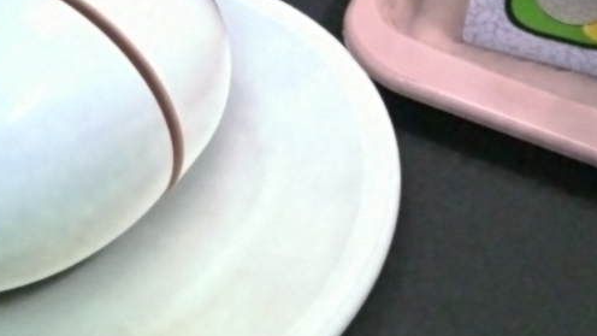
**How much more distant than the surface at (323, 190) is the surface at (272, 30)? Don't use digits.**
Twenty-two millimetres

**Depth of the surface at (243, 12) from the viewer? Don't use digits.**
One hundred forty-four millimetres

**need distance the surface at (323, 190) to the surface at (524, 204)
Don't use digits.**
Thirty-five millimetres

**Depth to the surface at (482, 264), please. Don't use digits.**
One hundred nineteen millimetres

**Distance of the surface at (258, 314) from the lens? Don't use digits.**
One hundred four millimetres

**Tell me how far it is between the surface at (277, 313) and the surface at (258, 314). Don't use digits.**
Three millimetres

